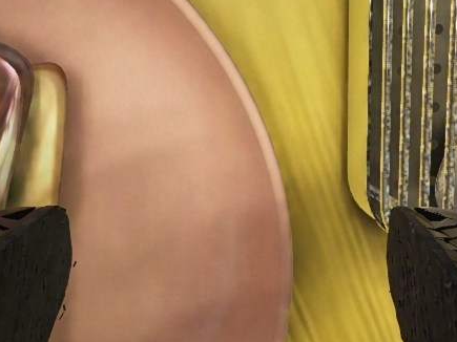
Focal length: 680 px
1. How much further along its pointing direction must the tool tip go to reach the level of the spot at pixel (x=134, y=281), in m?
Around 0.083 m forward.
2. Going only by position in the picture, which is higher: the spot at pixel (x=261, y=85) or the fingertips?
The spot at pixel (x=261, y=85) is higher in the picture.
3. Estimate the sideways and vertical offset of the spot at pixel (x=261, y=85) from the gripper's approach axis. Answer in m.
You'd move 0.004 m to the right and 0.015 m down.
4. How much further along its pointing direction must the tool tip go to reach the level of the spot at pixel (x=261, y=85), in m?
Around 0.108 m forward.
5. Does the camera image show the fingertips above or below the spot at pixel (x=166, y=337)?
The fingertips appear above the spot at pixel (x=166, y=337) in the camera image.
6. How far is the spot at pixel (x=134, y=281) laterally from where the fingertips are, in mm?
33 mm to the left or so.
